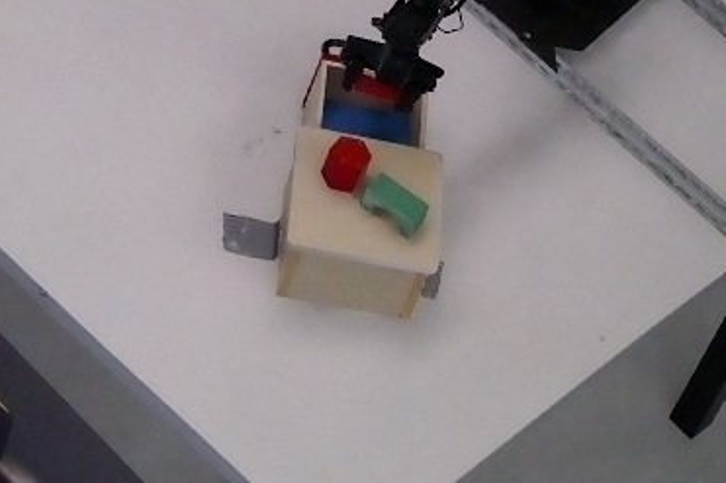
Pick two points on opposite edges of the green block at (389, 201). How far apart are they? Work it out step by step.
True size ≈ 6.5 cm
Opposite edges: (367, 186), (421, 224)
Apparent size = sqrt((421 - 367)^2 + (224 - 186)^2) = 66 px
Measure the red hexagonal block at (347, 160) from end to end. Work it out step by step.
True size ≈ 5.4 cm
Opposite edges: (336, 189), (356, 139)
Apparent size = sqrt((356 - 336)^2 + (189 - 139)^2) = 54 px
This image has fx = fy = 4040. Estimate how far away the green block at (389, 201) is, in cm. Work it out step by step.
Depth = focal length * true size / apparent size = 4040 * 6.5 / 66 = 397.9 cm
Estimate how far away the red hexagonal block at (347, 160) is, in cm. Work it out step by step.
Depth = focal length * true size / apparent size = 4040 * 5.4 / 54 = 404.0 cm
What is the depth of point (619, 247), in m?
4.18
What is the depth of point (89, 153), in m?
4.10
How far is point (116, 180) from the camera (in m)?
4.09
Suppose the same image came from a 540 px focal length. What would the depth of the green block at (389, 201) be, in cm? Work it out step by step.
Depth = focal length * true size / apparent size = 540 * 6.5 / 66 = 53.2 cm
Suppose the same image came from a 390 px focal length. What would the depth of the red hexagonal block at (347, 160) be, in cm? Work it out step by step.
Depth = focal length * true size / apparent size = 390 * 5.4 / 54 = 39.0 cm
